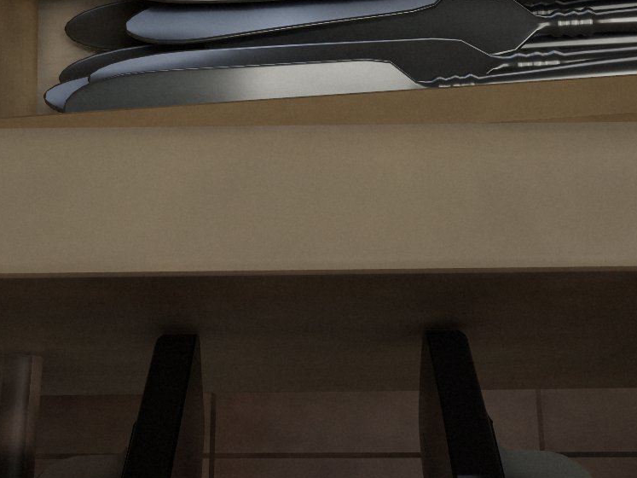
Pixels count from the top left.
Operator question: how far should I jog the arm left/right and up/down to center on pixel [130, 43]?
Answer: Left: 53 millimetres, up: 20 millimetres
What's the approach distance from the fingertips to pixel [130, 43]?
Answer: 132 millimetres
